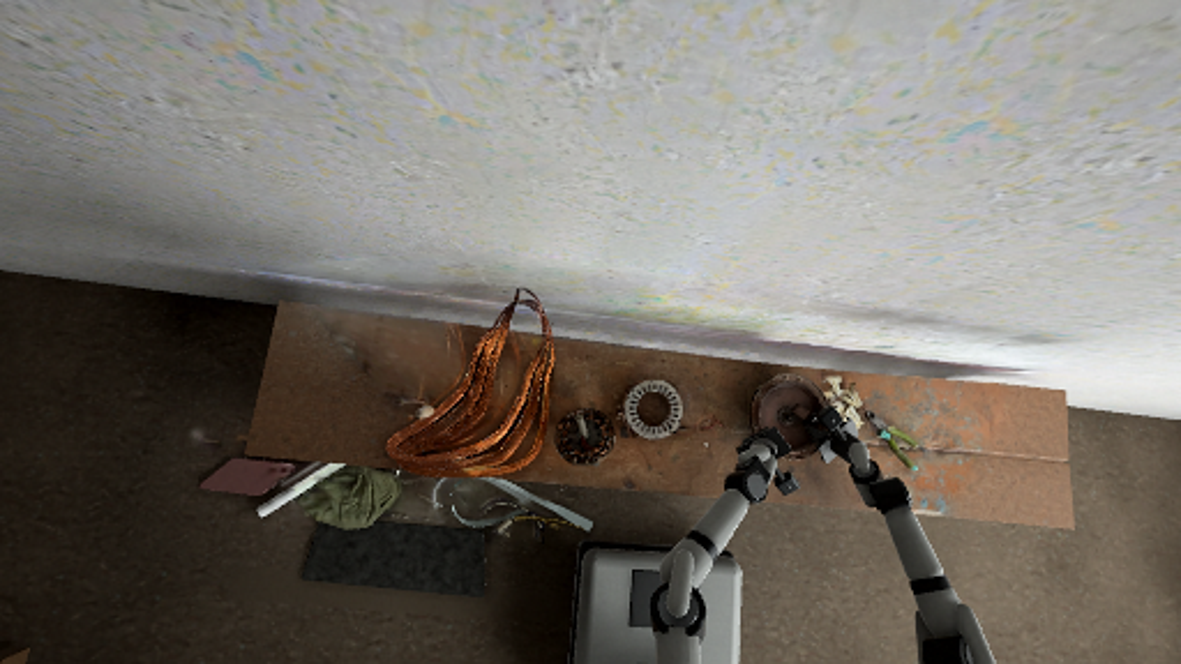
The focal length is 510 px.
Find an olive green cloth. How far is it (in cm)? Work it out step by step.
Position in the image: (342, 494)
Edges: (332, 474), (373, 520)
Apparent span = √((373 - 332)² + (520 - 474)²) = 62 px
Physical span ≈ 19.0 cm
Distance from the camera = focal length × physical span / apparent span = 510 × 19.0 / 62 = 156.3 cm
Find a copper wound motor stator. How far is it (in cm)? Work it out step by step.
Position in the image: (589, 432)
Edges: (553, 436), (615, 436)
Apparent span = 615 - 553 = 62 px
Physical span ≈ 14.2 cm
Distance from the camera = focal length × physical span / apparent span = 510 × 14.2 / 62 = 116.8 cm
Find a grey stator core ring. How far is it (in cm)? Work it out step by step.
Position in the image: (647, 434)
Edges: (649, 378), (649, 440)
Apparent span = 440 - 378 = 62 px
Physical span ≈ 14.5 cm
Distance from the camera = focal length × physical span / apparent span = 510 × 14.5 / 62 = 119.3 cm
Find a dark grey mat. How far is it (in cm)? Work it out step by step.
Position in the image: (439, 568)
Edges: (311, 547), (483, 564)
Apparent span = √((483 - 311)² + (564 - 547)²) = 173 px
Physical span ≈ 51.4 cm
Distance from the camera = focal length × physical span / apparent span = 510 × 51.4 / 173 = 151.5 cm
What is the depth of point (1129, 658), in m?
1.782
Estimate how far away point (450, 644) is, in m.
1.540
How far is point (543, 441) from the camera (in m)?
1.174
